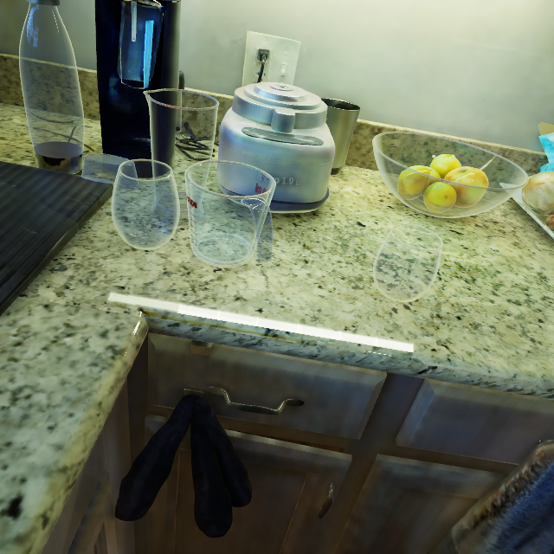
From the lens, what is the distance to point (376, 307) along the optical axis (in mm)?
589

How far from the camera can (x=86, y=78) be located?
978mm

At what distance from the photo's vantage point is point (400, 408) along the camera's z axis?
2.060ft

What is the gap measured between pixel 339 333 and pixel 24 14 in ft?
3.13

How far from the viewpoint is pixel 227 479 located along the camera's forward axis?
637mm

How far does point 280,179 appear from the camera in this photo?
28.60 inches

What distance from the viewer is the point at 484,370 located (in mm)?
522

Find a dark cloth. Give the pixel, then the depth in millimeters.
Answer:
[230,488], 641 millimeters

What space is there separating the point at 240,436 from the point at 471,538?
15.07 inches

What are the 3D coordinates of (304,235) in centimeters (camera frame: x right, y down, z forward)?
(4.4, -6.6, 72.2)

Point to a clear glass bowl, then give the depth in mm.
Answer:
(459, 201), 767 mm

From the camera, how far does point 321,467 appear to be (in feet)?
2.17

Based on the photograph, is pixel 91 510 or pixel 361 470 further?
pixel 361 470

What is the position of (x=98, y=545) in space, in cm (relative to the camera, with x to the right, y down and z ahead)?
(-23.4, 35.1, 58.4)

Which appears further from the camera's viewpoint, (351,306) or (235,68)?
(235,68)

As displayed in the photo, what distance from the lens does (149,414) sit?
2.188ft

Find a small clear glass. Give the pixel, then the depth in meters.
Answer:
(400, 255), 0.561 meters

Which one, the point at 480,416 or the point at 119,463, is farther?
the point at 119,463

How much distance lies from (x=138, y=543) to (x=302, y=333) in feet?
2.21

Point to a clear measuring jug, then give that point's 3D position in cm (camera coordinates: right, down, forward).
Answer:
[245,198], at (-3.8, -9.4, 53.7)

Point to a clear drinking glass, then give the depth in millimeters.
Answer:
(147, 196), 557 millimeters

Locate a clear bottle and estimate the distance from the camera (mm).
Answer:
(53,80), 672 mm

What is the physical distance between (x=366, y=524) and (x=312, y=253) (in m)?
0.47
